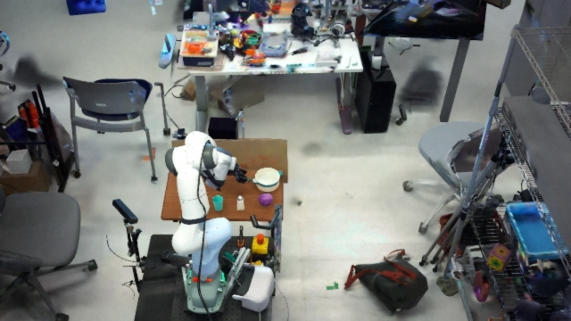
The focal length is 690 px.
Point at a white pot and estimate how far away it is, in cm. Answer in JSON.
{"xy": [263, 176], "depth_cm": 358.0}
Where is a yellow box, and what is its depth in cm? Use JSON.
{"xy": [259, 245], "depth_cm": 324.4}
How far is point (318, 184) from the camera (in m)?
4.597
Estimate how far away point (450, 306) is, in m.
3.904
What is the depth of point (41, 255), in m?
3.529
